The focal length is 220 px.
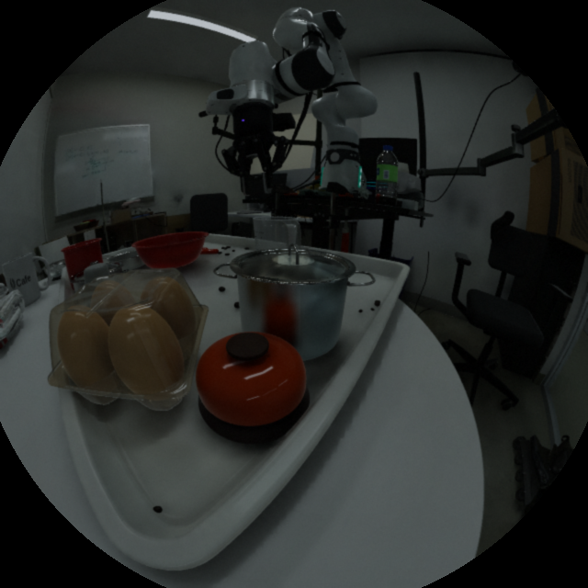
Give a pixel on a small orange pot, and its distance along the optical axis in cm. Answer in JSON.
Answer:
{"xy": [241, 398], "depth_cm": 9.2}

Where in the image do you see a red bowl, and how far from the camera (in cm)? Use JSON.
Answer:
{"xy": [182, 249], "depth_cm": 34.6}

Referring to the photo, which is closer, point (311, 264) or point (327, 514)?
point (327, 514)

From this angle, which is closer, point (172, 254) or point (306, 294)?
point (306, 294)

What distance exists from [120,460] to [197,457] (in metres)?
0.046

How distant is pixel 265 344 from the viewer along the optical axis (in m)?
0.113

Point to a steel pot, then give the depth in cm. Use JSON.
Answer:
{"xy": [278, 316], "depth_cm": 14.5}

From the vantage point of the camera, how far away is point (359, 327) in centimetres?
21.4

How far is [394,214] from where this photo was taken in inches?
20.64

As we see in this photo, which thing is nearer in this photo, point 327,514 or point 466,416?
point 327,514

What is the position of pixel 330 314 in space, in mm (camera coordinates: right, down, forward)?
(26, 15, 154)

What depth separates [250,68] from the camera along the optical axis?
9.70 inches

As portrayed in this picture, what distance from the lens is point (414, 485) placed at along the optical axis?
0.072m

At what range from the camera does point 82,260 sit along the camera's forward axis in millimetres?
254

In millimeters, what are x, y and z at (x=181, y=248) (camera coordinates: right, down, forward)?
(-195, -79, 344)

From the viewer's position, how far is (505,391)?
718 millimetres

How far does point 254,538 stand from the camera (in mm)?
52

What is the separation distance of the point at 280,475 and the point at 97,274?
0.224 m

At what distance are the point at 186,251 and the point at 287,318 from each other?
0.297m

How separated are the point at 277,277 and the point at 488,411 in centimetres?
136.2

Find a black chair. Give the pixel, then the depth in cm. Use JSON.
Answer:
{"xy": [495, 317], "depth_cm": 67.5}
